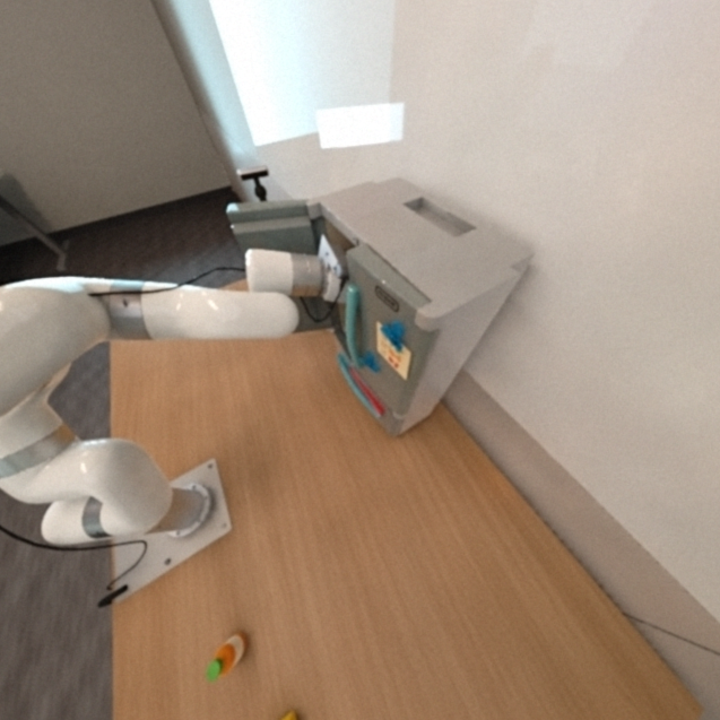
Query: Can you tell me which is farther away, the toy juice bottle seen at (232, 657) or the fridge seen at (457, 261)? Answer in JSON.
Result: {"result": "toy juice bottle"}
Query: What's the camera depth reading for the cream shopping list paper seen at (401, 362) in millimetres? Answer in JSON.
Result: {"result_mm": 389}
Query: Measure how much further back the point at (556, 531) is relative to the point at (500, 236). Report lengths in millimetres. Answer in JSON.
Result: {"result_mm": 277}
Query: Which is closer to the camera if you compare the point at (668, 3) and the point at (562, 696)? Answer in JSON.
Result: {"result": "point at (668, 3)"}
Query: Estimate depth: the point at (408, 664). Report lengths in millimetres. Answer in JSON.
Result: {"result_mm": 507}
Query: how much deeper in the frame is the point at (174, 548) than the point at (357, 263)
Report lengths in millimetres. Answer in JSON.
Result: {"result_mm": 280}
